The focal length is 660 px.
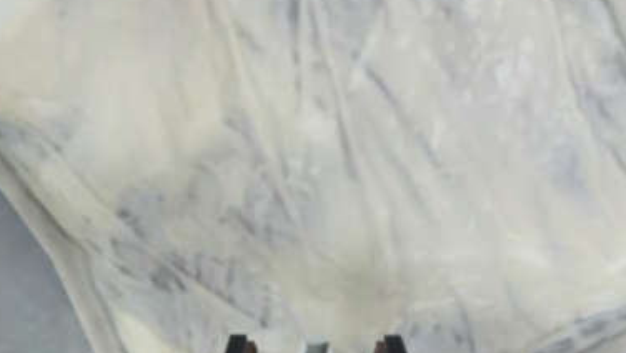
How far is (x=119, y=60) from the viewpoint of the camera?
275mm

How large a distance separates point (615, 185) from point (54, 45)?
0.806 ft

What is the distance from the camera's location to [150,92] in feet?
0.899

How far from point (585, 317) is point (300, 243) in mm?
131

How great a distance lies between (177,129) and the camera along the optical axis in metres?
0.275

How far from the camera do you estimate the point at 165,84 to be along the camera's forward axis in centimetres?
27.4

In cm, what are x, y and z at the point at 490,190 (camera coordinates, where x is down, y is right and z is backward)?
(0.6, 7.7, -28.9)

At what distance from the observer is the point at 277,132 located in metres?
0.280

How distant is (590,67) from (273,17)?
0.138 metres

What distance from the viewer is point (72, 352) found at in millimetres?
307

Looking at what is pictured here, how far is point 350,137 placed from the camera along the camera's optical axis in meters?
0.286

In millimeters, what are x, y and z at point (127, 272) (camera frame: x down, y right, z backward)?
(42, -83, -295)

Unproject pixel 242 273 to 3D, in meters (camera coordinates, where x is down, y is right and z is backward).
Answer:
(0.043, -0.031, -0.293)

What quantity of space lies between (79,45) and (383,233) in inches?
5.93

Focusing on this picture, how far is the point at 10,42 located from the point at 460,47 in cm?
18.7

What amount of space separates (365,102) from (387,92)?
0.010 metres

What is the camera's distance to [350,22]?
0.281 metres

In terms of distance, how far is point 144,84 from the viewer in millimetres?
274
